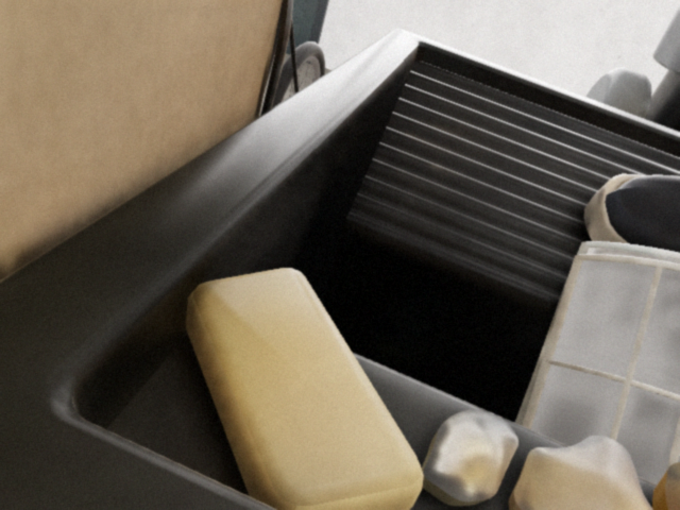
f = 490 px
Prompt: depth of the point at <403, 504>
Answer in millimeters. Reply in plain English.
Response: Maybe 125 millimetres.

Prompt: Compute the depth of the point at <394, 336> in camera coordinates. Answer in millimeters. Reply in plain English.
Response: The point at <394, 336> sits about 487 millimetres away.

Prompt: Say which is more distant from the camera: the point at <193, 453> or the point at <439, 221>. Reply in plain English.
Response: My answer is the point at <439, 221>.

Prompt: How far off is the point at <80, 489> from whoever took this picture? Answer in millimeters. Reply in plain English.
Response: The depth is 93 millimetres.

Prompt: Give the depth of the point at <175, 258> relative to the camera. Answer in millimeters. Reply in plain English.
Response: 152 millimetres, roughly.

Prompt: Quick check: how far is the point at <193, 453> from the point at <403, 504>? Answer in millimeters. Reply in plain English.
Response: 58 millimetres or so.

